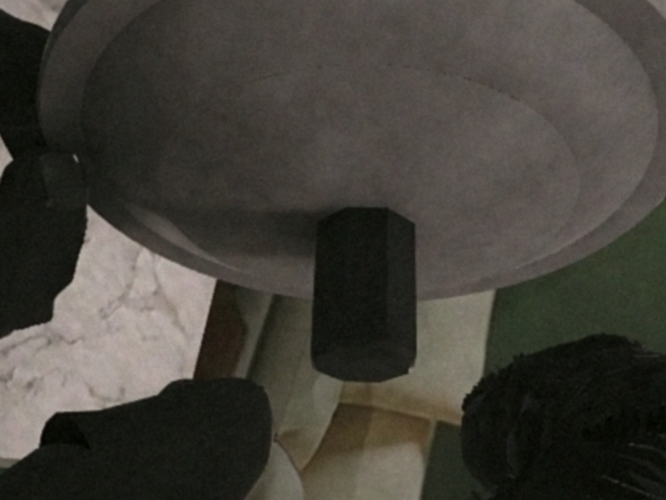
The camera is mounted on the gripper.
Depth check: is the spot at pixel column 554, row 377 in front of the spot at pixel column 430, row 15 from the camera's point of view? Yes or no? yes
Looking at this photo, what's the depth of the grey disc located at column 238, row 57 (mm)? 147
Ranking the spot at pixel column 505, row 145 and the spot at pixel column 645, row 320 by distance from the camera, which comes out farther? spot at pixel column 645, row 320
At what distance from the camera does the spot at pixel column 436, row 357 appear (mm)? 930
From the camera, how far is the spot at pixel column 280, row 383 (mm)? 983
If I'm looking through this camera, how far away is the spot at pixel column 346, row 455 (mm)? 912
